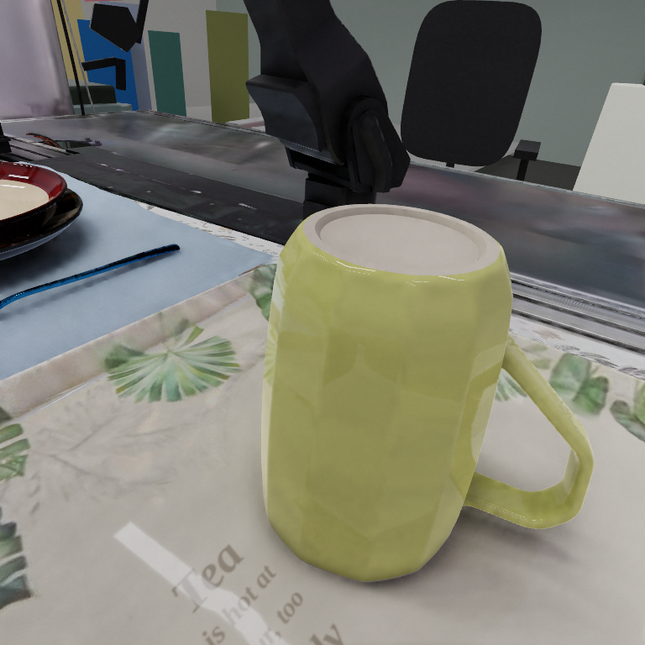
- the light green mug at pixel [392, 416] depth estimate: 12 cm
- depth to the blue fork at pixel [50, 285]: 31 cm
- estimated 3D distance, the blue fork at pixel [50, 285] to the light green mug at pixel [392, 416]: 29 cm
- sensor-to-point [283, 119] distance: 30 cm
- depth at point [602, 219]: 59 cm
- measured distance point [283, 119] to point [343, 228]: 20 cm
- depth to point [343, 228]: 14 cm
